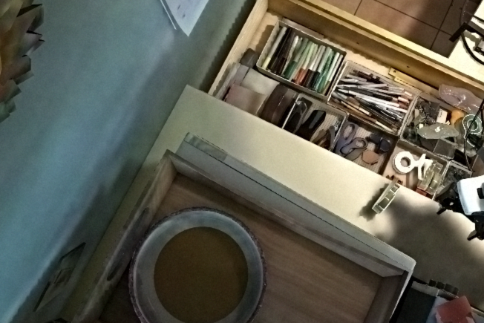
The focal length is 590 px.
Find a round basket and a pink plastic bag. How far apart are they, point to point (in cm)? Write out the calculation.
Round basket: pixel (206, 263), depth ≈ 111.0 cm
Pink plastic bag: pixel (453, 94), depth ≈ 163.2 cm
Difference across the image ≈ 70.2 cm
Depth difference = 163.2 - 111.0 = 52.2 cm
Total distance = √(difference across the image² + depth difference²) = √(70.2² + 52.2²) = 87.5 cm
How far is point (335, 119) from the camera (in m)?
1.704
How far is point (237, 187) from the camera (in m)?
1.158
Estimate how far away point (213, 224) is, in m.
1.124
